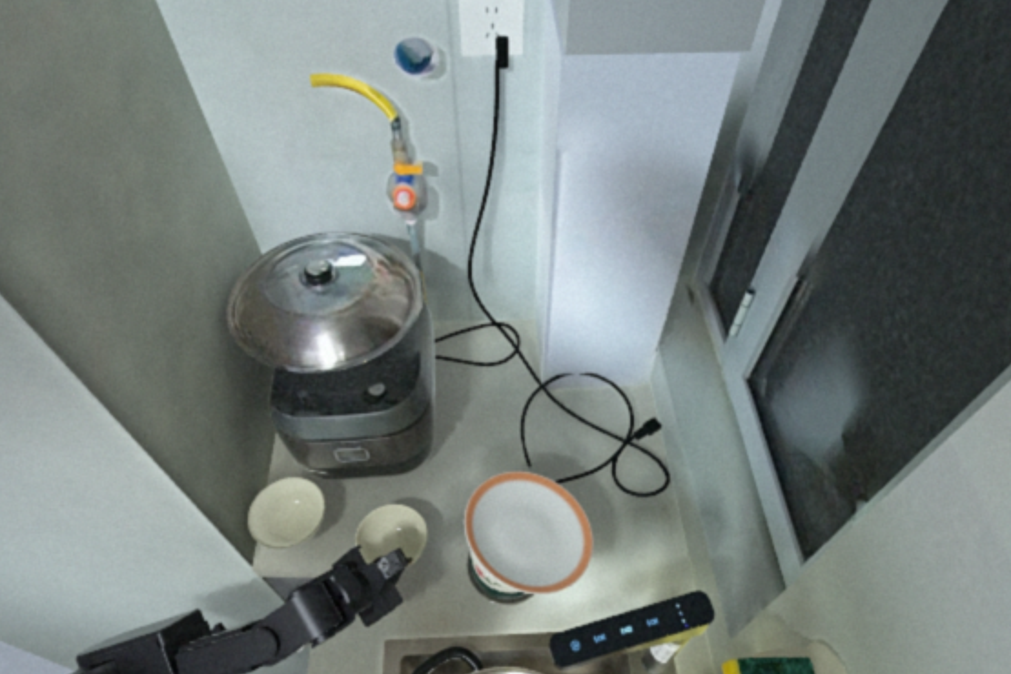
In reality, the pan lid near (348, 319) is 30.1 centimetres wide.
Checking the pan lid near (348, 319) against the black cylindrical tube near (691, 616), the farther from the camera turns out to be the pan lid.
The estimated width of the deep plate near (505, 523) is 19.6 centimetres.
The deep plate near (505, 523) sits 95.2 centimetres from the camera.
